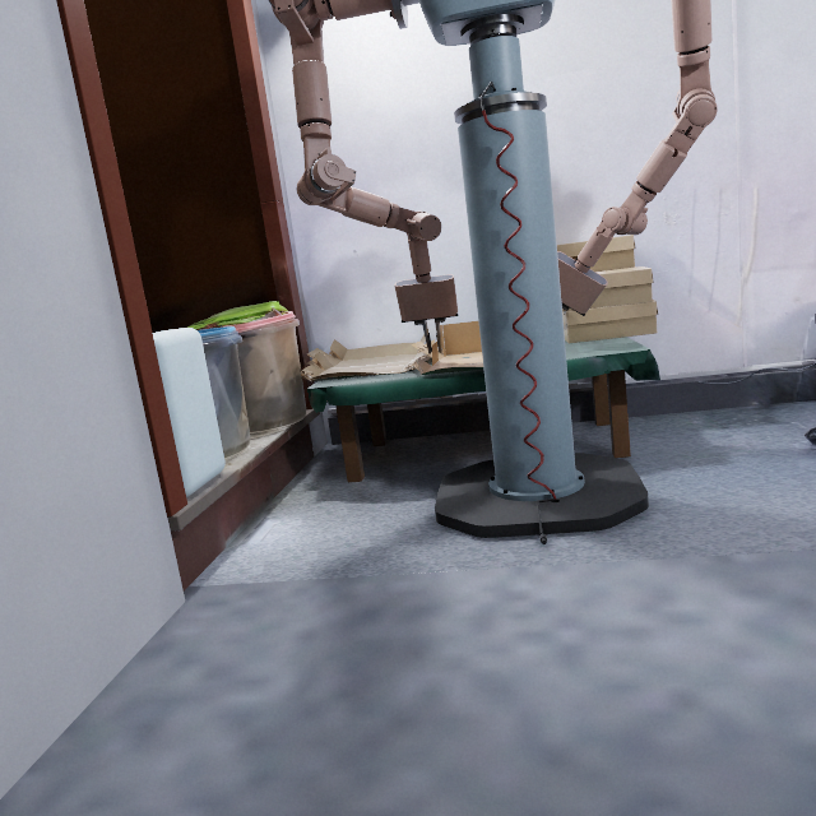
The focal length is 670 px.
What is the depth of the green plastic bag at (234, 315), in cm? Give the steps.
Actual size ≈ 24.7 cm
Edges: (195, 323), (284, 307)
Apparent size = sqrt((284 - 195)^2 + (323 - 307)^2) = 90 px
Depth = focal length * actual size / apparent size = 670 * 24.7 / 90 = 183.9 cm
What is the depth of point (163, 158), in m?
1.997
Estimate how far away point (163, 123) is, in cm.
197.0
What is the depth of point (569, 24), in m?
1.891
